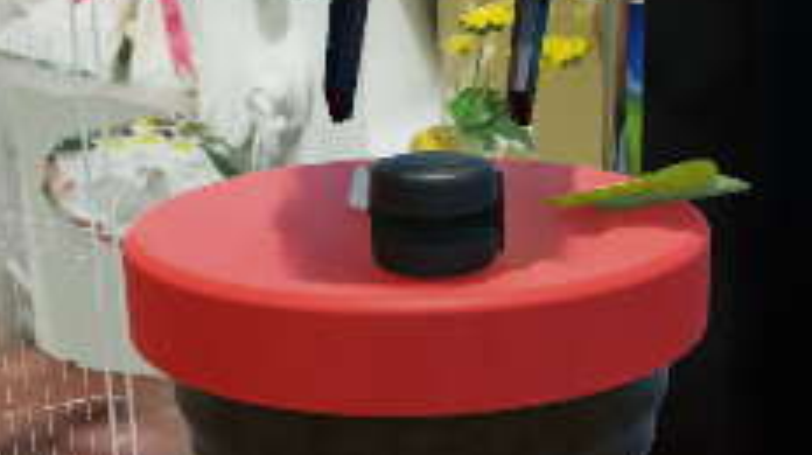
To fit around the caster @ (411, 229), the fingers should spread 5.3 cm.
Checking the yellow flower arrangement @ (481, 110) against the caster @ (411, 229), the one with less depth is the caster.
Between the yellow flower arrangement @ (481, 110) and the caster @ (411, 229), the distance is 112.1 cm.
